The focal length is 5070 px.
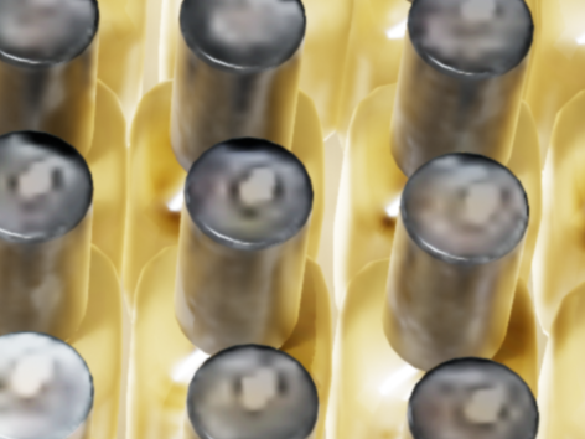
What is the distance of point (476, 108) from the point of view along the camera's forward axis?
0.625m

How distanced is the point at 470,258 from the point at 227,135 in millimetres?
41

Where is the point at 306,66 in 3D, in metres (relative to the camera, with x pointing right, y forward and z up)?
(0.002, 0.664, 0.020)

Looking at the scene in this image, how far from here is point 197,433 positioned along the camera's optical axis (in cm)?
59.2

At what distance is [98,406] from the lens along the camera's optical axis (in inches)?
24.89

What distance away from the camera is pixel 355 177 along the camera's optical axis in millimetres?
648

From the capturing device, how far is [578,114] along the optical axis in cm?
65.3

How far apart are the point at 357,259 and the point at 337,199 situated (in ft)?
0.101

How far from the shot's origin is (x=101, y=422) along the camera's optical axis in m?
0.636

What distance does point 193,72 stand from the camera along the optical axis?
0.621 meters

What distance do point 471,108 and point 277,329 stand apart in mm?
36

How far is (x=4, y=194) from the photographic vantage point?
60.5cm

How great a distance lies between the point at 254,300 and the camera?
0.616 m

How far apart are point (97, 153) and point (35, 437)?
0.213 ft

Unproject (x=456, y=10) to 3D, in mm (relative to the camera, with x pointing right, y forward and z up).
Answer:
(20, 622, 26)

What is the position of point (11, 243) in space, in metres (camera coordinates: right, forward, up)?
(-0.033, 0.603, -0.003)
